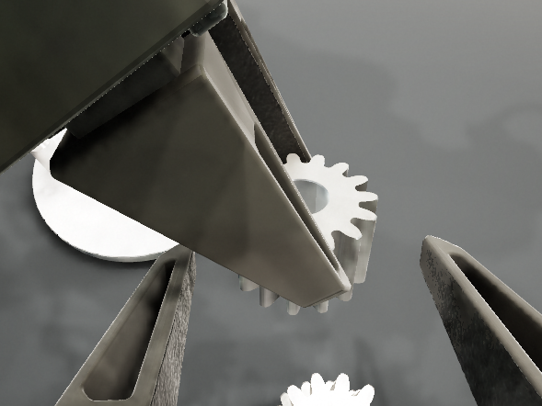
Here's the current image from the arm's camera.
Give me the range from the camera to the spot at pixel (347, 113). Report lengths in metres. 0.29 metres
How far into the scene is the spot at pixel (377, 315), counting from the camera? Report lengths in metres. 0.22 metres
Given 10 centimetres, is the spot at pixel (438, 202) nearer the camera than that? no
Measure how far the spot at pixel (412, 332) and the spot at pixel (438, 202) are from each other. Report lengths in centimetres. 8 centimetres
